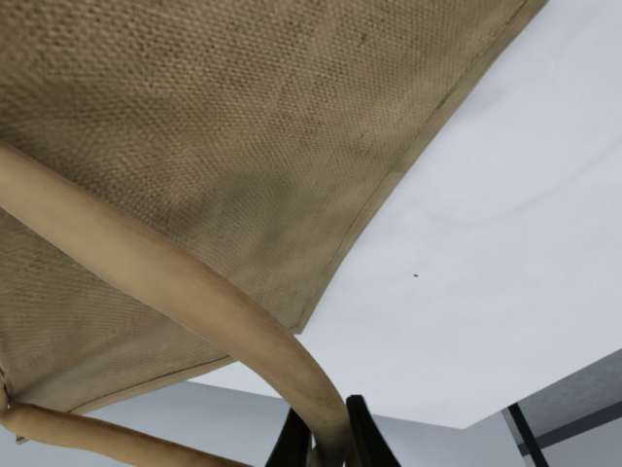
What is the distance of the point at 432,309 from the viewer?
40.8 centimetres

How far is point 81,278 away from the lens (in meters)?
0.160

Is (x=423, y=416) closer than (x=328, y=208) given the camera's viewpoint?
No

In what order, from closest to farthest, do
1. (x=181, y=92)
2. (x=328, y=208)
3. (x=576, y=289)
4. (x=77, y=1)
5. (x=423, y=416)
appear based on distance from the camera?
(x=77, y=1), (x=181, y=92), (x=328, y=208), (x=576, y=289), (x=423, y=416)

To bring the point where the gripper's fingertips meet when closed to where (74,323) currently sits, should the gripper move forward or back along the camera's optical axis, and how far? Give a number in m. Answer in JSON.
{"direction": "forward", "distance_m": 0.050}

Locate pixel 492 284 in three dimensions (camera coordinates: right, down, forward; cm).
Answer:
(19.9, 5.6, 38.5)

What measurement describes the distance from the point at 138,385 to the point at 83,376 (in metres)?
0.069

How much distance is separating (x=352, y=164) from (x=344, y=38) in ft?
0.298

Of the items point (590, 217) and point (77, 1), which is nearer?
point (77, 1)

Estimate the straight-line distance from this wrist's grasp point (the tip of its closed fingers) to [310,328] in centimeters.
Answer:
28.6

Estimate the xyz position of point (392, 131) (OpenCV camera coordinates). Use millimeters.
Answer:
(53, -66, 229)

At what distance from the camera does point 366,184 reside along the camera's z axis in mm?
265

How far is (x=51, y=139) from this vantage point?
0.114 meters

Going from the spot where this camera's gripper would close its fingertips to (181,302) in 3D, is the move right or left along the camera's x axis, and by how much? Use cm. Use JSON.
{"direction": "left", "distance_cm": 3.7}

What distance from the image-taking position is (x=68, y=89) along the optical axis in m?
0.110

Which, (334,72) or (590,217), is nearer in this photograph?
(334,72)

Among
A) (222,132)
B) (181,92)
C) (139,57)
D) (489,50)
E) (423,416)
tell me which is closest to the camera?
(139,57)

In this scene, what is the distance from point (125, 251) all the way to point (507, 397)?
692 mm

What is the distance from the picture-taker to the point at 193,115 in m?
0.152

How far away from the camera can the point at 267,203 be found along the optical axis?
0.232m

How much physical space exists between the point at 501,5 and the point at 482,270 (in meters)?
0.258

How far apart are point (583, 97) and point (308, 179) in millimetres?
205

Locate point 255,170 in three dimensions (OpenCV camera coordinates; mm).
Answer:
(-32, -36, 203)

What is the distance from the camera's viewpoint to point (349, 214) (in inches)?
11.33

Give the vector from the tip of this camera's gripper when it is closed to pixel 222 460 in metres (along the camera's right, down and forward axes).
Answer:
(-0.050, 0.042, 0.040)

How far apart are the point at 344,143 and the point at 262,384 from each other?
1.303 ft

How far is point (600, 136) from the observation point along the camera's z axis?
0.271m
